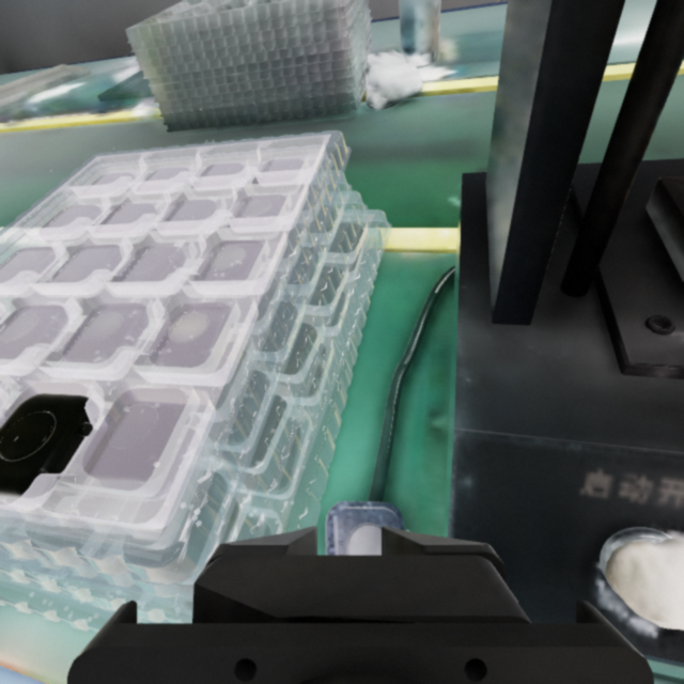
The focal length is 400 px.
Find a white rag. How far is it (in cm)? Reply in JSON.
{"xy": [398, 77], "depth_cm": 61.0}
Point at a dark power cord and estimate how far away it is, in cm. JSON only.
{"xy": [378, 473], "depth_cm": 21.4}
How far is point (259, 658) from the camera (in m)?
0.069
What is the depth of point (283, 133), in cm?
61.4
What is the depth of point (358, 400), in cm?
25.8
